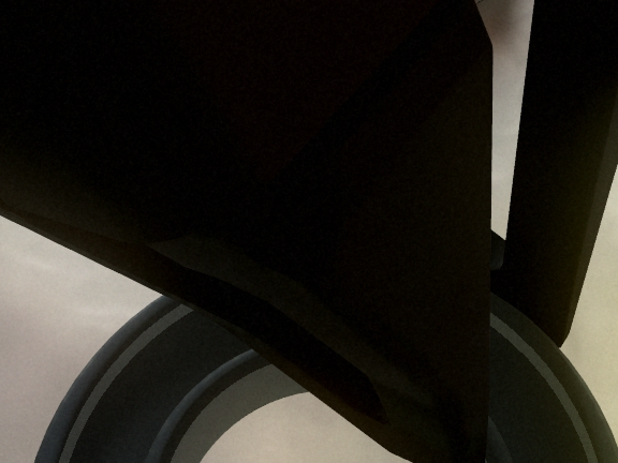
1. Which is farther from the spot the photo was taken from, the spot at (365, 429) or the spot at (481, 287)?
The spot at (365, 429)
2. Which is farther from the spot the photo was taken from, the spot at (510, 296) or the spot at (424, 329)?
The spot at (510, 296)
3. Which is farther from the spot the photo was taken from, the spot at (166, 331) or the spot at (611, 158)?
The spot at (166, 331)
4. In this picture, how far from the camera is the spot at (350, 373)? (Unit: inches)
4.3 in
